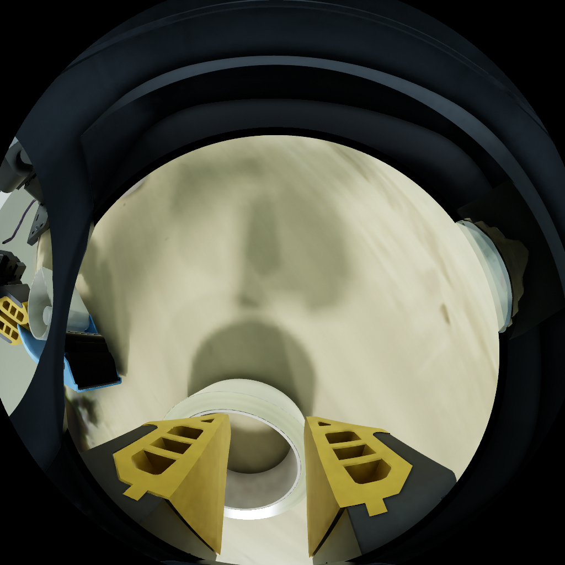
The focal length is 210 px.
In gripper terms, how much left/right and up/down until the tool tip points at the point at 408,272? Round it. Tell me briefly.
5 in to the right and 2 in up, roughly.
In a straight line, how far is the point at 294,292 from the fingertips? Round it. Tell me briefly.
4 in from the fingertips.
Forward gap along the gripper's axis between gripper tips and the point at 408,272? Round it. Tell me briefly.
It's 4 in.
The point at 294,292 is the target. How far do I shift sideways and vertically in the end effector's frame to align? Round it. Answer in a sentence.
It's 1 in to the right and 2 in up in the gripper's frame.
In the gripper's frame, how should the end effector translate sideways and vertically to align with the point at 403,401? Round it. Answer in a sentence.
It's 5 in to the right and 2 in down in the gripper's frame.
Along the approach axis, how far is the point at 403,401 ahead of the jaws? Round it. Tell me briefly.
2 in or so.
